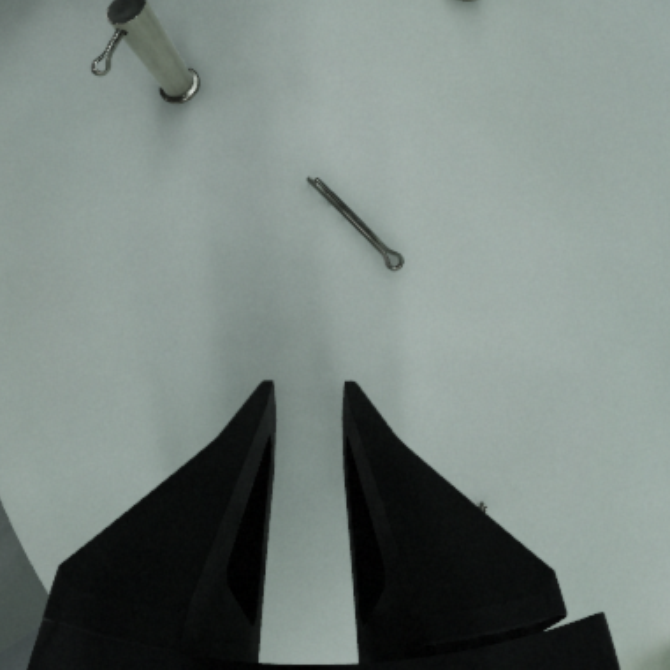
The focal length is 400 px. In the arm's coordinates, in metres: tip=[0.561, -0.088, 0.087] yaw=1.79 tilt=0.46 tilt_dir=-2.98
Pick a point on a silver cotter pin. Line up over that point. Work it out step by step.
Silver cotter pin: pixel (354, 222)
Spot straight below the gripper: (306, 355)
Offset right in the image ≈ 0.019 m
Offset up in the image ≈ 0.054 m
Image right, in the arm's axes = (cos(yaw), sin(yaw)) = (cos(1.79), sin(1.79)) = (-0.217, 0.976)
Image up, in the arm's axes = (-sin(yaw), cos(yaw)) = (-0.976, -0.217)
Move = offset right · image right + offset up · image up = 0.019 · (-0.217, 0.976) + 0.054 · (-0.976, -0.217) = (-0.057, 0.007) m
New position = tip + move = (0.561, -0.088) + (-0.057, 0.007) = (0.504, -0.081) m
Distance to move = √((-0.057)² + 0.007²) = 0.057 m
Lined up to begin with (within 0.02 m)? 0.057 ≥ 0.02, so no
